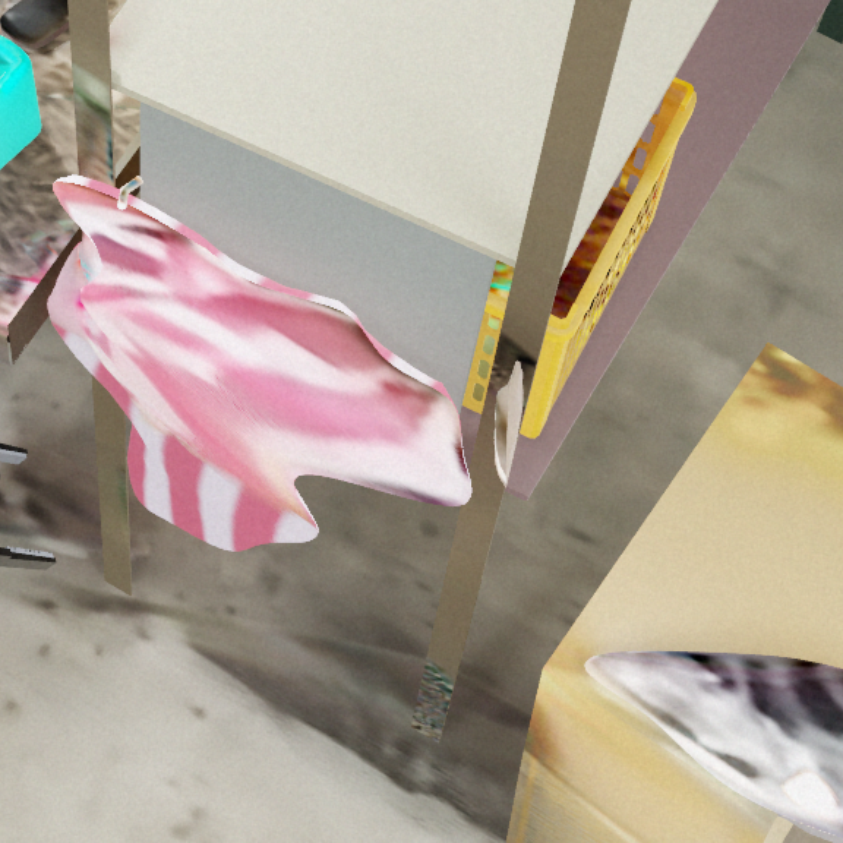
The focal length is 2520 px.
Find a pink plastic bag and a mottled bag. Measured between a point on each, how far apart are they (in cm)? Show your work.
Pink plastic bag: pixel (296, 390), depth ≈ 225.0 cm
Mottled bag: pixel (780, 735), depth ≈ 228.3 cm
Gap in the image plane ≈ 54.1 cm
Depth gap = 228.3 - 225.0 = 3.3 cm
Straight-line distance = √(gap in the image plane² + depth gap²) = √(54.1² + 3.3²) = 54.2 cm
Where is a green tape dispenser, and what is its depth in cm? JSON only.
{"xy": [3, 90], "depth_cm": 232.4}
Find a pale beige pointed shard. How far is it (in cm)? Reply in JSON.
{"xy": [505, 426], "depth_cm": 211.0}
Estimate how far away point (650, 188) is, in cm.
228.1
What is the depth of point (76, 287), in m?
2.368
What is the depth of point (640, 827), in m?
2.510
